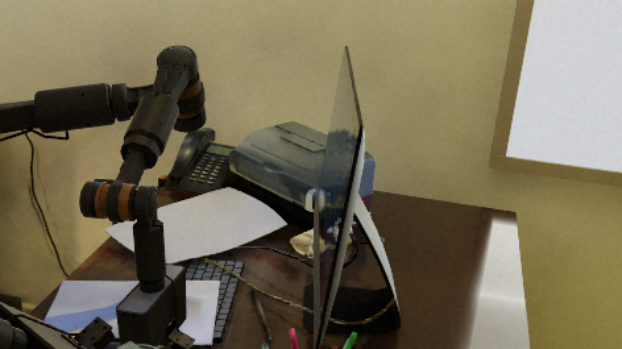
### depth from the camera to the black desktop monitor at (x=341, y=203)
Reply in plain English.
From the lens, the black desktop monitor at (x=341, y=203) is about 1.08 m away.

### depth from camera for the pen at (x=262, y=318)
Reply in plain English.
The pen at (x=262, y=318) appears at a camera distance of 1.36 m.

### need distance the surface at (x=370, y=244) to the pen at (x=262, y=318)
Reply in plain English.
The 3D distance between the surface at (x=370, y=244) and the pen at (x=262, y=318) comes to 0.25 m.

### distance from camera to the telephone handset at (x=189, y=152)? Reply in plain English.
Seen from the camera, the telephone handset at (x=189, y=152) lies at a depth of 1.91 m.

